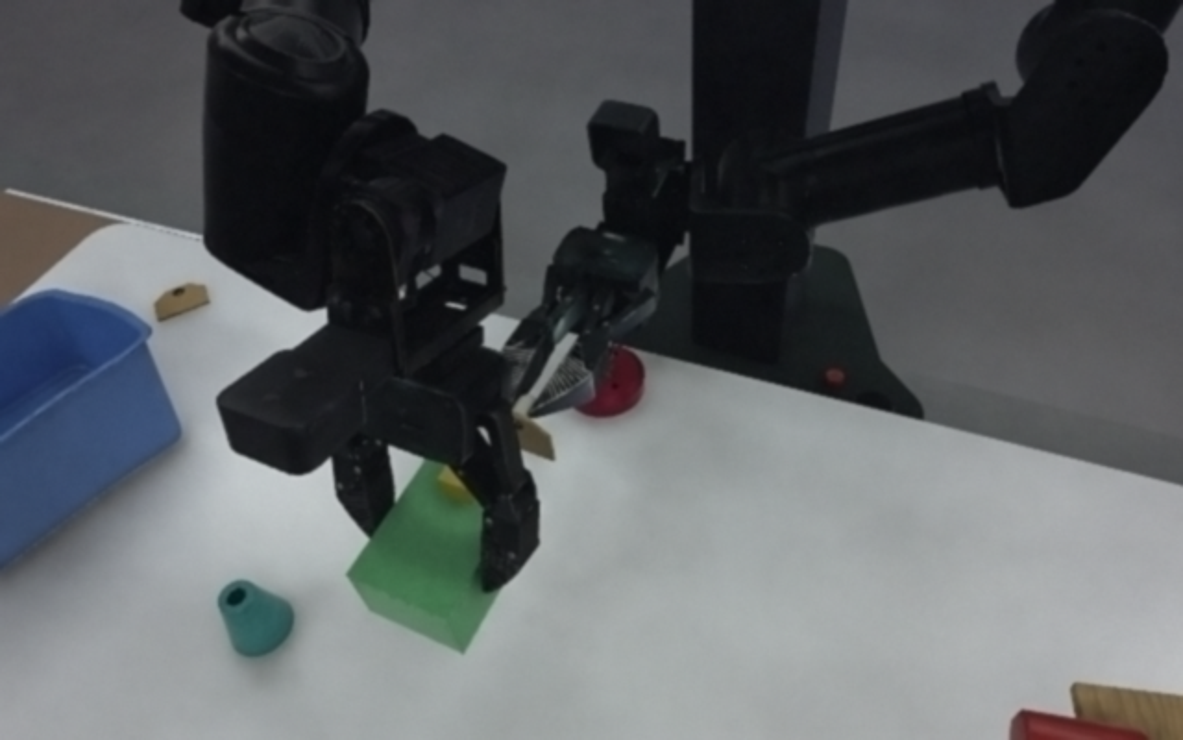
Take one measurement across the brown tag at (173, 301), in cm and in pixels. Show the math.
Actual size ≈ 5.4 cm
Edges: (155, 309), (206, 290)
Size in the image = √((206 - 155)² + (309 - 290)²) = 54 px
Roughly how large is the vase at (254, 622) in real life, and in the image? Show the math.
Actual size ≈ 5.9 cm
Edges: (218, 604), (286, 638)
Size in the image = √((286 - 218)² + (638 - 604)²) = 76 px
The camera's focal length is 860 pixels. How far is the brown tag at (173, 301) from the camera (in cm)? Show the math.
Distance = focal length × actual size / size in the image = 860 × 5.4 / 54 = 86.0 cm
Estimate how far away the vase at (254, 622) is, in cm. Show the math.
Distance = focal length × actual size / size in the image = 860 × 5.9 / 76 = 66.8 cm
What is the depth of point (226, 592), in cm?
62.1
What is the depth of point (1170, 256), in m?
1.891
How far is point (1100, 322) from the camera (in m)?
1.787
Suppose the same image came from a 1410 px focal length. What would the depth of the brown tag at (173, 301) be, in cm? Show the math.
Distance = focal length × actual size / size in the image = 1410 × 5.4 / 54 = 141.0 cm
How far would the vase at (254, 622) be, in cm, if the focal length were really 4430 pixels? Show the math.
Distance = focal length × actual size / size in the image = 4430 × 5.9 / 76 = 343.9 cm
